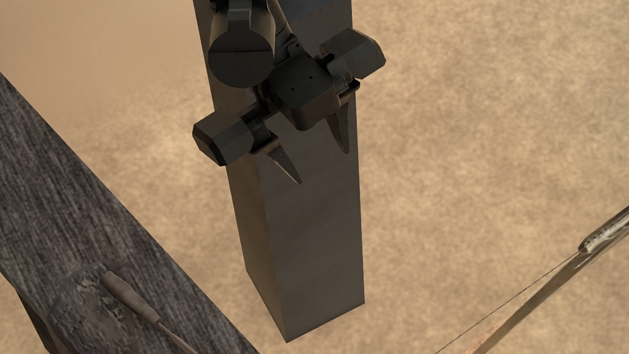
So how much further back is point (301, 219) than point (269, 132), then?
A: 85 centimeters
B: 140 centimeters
A
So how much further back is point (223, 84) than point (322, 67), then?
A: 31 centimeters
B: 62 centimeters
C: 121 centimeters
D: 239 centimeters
B
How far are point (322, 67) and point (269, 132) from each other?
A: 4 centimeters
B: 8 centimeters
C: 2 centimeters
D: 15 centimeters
B
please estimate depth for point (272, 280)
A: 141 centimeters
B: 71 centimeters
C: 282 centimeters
C
